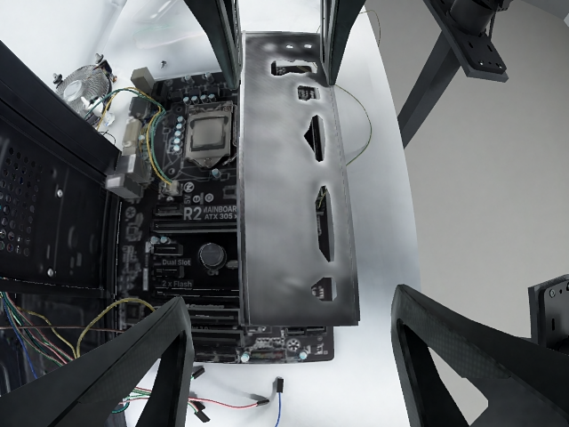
- Along the gripper's forward direction, how far do the fingertips have left to the metal port shield plate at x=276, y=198? Use centimeters. Format: JSON
- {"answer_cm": 4.5}
- Along the gripper's forward direction, how far do the fingertips have left to the surface at x=301, y=320? Use centimeters. Format: JSON
- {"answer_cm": 0.9}
- Along the gripper's forward direction, how far do the fingertips have left to the surface at x=300, y=294? Use centimeters. Format: JSON
- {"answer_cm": 1.6}
